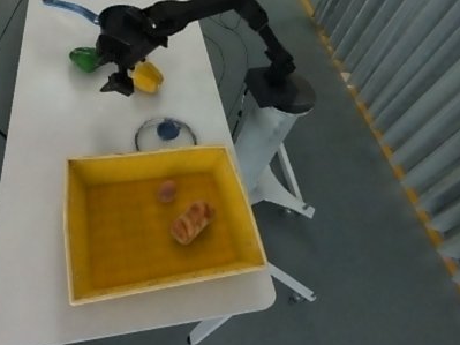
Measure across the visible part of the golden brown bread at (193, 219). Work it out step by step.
Physical size: about 11.7 cm
Opposite edges: (175, 238), (210, 203)
Apparent size = sqrt((210 - 175)^2 + (238 - 203)^2) = 49 px
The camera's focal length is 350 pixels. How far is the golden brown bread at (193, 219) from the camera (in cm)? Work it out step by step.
Distance = focal length * physical size / apparent size = 350 * 11.7 / 49 = 83.6 cm
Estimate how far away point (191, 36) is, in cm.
129.2
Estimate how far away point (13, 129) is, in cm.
91.5
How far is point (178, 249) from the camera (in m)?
0.80
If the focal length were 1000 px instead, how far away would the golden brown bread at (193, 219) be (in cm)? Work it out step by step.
Distance = focal length * physical size / apparent size = 1000 * 11.7 / 49 = 238.8 cm
